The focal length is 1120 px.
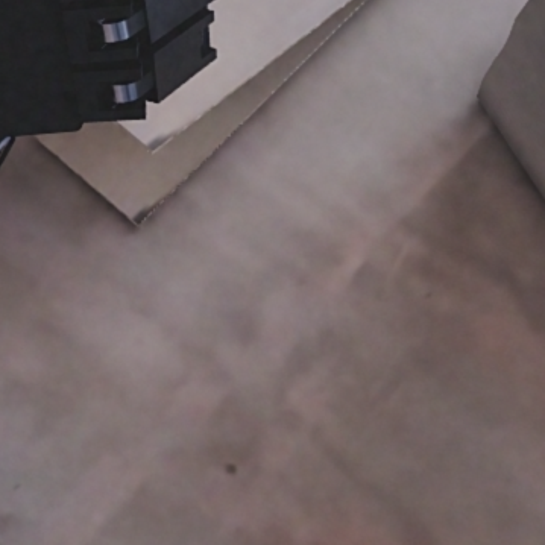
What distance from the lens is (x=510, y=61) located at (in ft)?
2.314

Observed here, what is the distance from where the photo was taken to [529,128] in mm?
719

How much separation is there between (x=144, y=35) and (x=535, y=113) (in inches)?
11.63

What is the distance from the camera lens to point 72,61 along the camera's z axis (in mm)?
501

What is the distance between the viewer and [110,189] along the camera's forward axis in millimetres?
704

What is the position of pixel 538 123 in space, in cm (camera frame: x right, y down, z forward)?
(16.6, -9.4, 70.7)

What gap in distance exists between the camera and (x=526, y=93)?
70.6cm

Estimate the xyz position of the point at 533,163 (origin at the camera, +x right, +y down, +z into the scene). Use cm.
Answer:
(16.9, -7.1, 73.5)

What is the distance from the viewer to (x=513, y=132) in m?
0.740

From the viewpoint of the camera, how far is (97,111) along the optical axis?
51.7 centimetres

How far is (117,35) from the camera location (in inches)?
19.53

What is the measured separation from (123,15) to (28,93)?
6.2 centimetres

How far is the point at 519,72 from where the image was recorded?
2.301ft

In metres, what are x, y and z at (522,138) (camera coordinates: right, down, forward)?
(0.162, -0.087, 0.732)
